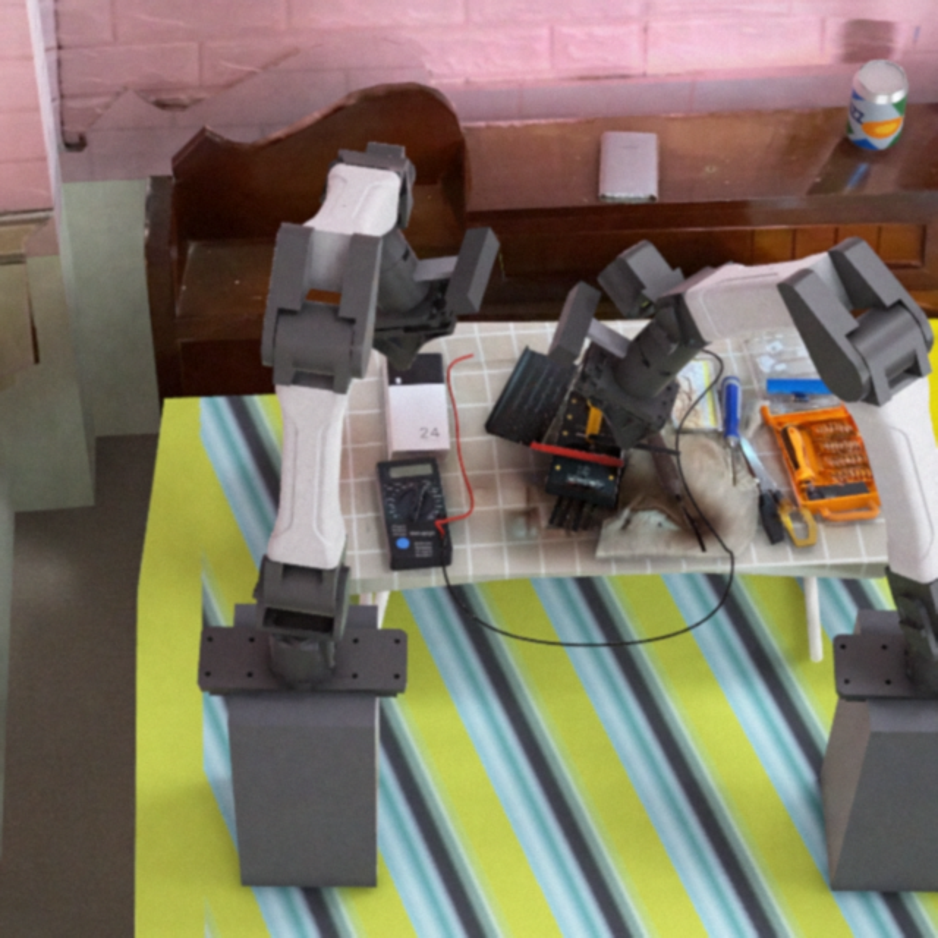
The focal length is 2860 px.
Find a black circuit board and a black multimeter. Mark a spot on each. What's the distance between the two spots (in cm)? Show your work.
Black circuit board: at (572, 474), depth ≈ 299.4 cm
Black multimeter: at (409, 519), depth ≈ 294.3 cm
Difference in the image plane ≈ 17.6 cm
Depth difference = 299.4 - 294.3 = 5.1 cm
Distance = sqrt(difference in the image plane^2 + depth difference^2) = sqrt(17.6^2 + 5.1^2) = 18.3 cm
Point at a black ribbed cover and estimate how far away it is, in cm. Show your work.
Location: (523, 396)
Opposite edges: (505, 384), (559, 409)
Size in pixels = sqrt((559 - 505)^2 + (409 - 384)^2) = 60 px
Physical size ≈ 6.4 cm
Depth = focal length * physical size / size in pixels = 2860 * 6.4 / 60 = 305.1 cm
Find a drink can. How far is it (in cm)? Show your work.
Location: (885, 87)
Opposite edges: (869, 149), (884, 60)
Size in pixels = sqrt((884 - 869)^2 + (149 - 60)^2) = 90 px
Physical size ≈ 10.3 cm
Depth = focal length * physical size / size in pixels = 2860 * 10.3 / 90 = 327.3 cm
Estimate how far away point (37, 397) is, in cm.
367.7
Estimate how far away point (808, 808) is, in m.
3.03
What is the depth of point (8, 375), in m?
3.64
